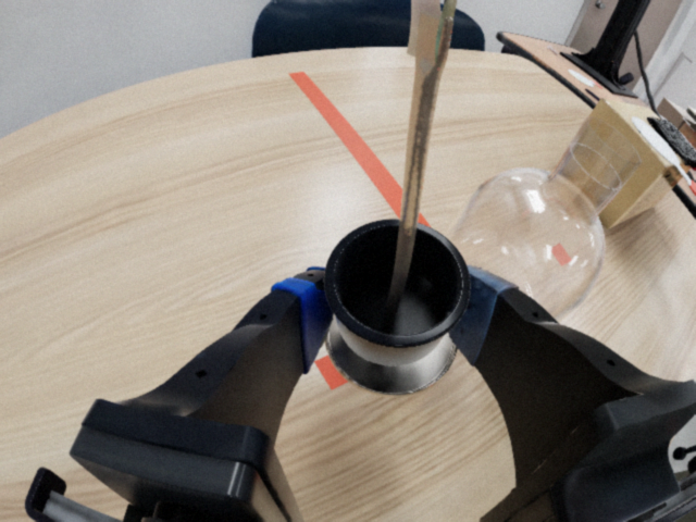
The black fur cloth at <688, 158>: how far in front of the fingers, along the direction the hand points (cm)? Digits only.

16.9

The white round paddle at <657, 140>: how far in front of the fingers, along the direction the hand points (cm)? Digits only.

17.4

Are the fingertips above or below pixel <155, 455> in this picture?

above

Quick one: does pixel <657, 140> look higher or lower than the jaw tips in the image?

higher

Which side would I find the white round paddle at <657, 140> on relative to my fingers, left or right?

right

